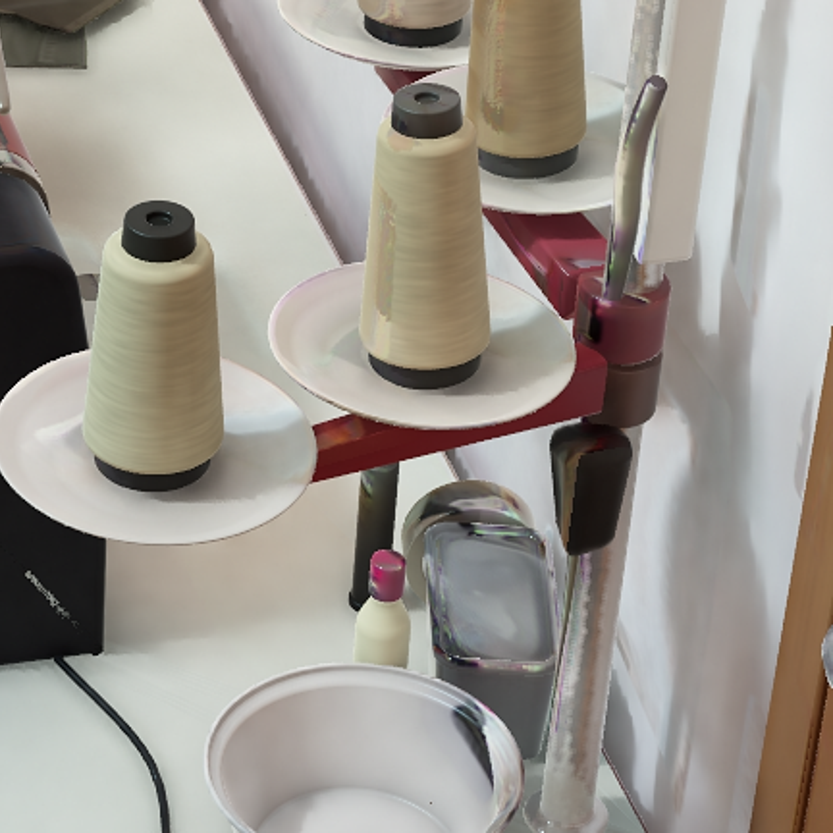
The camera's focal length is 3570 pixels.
less depth (the cream thread cone located at (430, 288) vs the small bottle): The cream thread cone
Euclidean distance the small bottle located at (380, 633) to the beige thread cone located at (178, 409): 1.0 feet
true length of the beige thread cone located at (178, 409): 0.4 feet
the beige thread cone located at (178, 409) z-depth: 4.5 feet
the cream thread cone located at (430, 288) max extent: 0.4 feet
